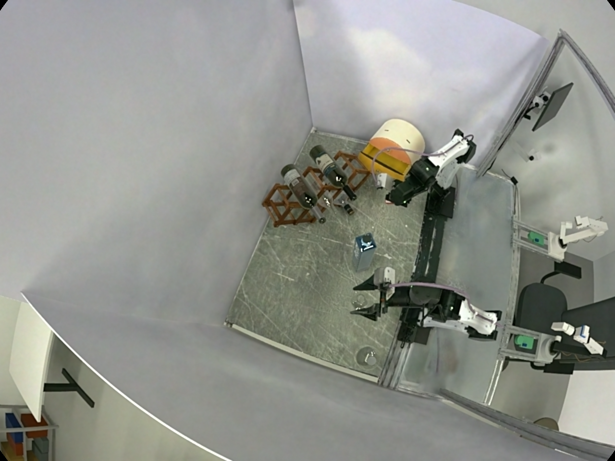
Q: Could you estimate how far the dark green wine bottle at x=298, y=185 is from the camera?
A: 1.003 m
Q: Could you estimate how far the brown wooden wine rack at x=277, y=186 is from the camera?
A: 1.034 m
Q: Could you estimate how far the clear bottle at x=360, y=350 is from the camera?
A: 0.839 m
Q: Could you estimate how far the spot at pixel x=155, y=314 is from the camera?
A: 0.661 m
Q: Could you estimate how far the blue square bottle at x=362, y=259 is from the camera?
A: 0.918 m
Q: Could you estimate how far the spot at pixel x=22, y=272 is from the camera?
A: 0.257 m
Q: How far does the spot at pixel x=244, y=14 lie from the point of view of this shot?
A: 0.577 m
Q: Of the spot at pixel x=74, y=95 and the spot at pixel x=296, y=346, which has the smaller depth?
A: the spot at pixel x=74, y=95
